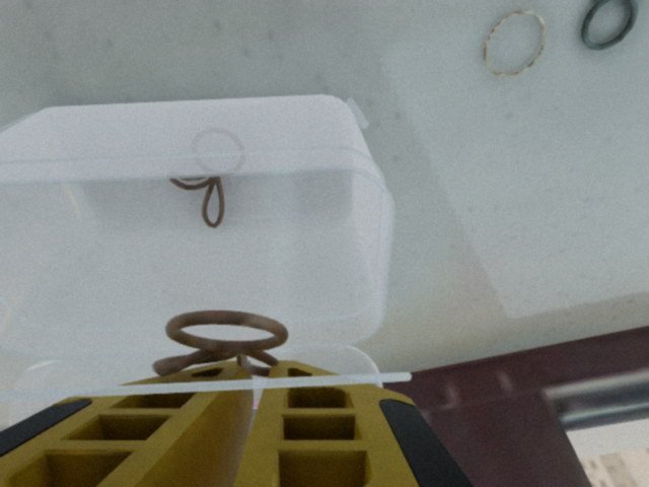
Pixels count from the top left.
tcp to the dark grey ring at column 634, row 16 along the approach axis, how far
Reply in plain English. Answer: To be level with the dark grey ring at column 634, row 16, the gripper must still advance 66 millimeters.
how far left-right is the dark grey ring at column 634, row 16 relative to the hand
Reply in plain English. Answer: Measured sideways from the fingers, the position of the dark grey ring at column 634, row 16 is 115 millimeters right.
